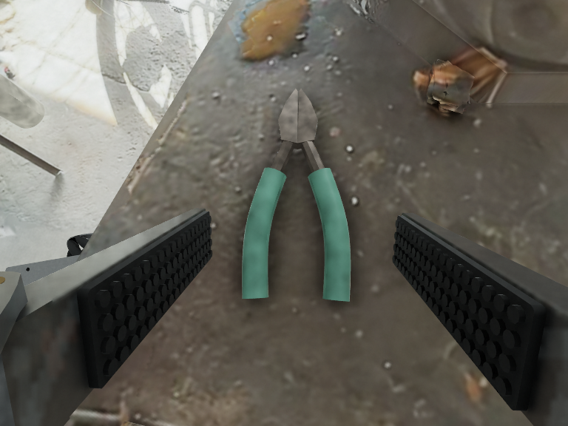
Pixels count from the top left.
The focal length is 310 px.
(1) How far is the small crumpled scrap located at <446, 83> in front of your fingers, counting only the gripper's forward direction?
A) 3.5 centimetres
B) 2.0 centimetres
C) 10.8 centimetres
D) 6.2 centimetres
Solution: D) 6.2 centimetres
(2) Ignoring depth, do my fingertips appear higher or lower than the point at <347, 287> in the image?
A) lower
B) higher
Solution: B) higher
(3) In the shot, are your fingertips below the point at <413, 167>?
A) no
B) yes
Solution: B) yes
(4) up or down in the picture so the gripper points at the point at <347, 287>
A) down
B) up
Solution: A) down
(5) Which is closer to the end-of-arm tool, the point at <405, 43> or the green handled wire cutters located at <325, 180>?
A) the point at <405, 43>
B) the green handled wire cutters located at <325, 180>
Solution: B) the green handled wire cutters located at <325, 180>
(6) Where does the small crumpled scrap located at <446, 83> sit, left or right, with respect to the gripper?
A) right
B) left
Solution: A) right
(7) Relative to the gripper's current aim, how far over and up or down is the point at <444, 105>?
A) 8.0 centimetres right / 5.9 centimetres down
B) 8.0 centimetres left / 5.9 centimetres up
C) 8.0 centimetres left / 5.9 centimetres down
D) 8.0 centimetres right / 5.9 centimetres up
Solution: D) 8.0 centimetres right / 5.9 centimetres up
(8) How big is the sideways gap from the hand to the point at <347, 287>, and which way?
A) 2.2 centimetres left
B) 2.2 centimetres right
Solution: B) 2.2 centimetres right
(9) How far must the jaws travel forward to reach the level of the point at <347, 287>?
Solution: 1.2 centimetres
